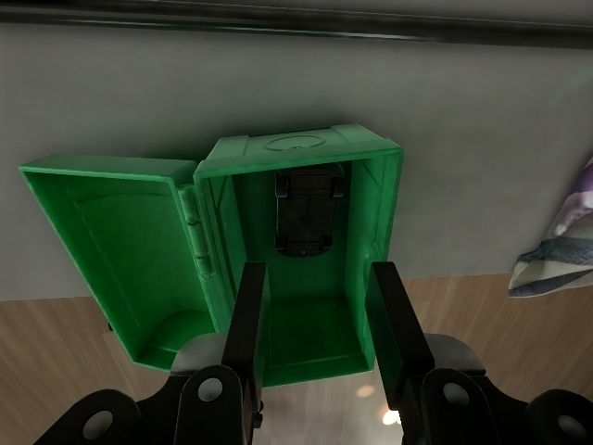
The toy car seen at (324, 182) — how much sideways and how much up or down to line up? [centimeters] Digits only. Count right and up as positive.
(+0.6, +1.4)
tcp to the point at (486, 235) along the approach axis, how far
[centimeters] Digits only.
10.3
Shift needed to aim at the dark bar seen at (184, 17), excluding any forward motion? [centimeters] Digits only. Positive means right and up.
(-5.2, +8.0)
Is the point at (486, 235) on the left or right of the gripper as seen in the photo?
right
Would a 13 centimeters advance of the TCP along its approach vector fall short of the toy car seen at (324, 182)?
no
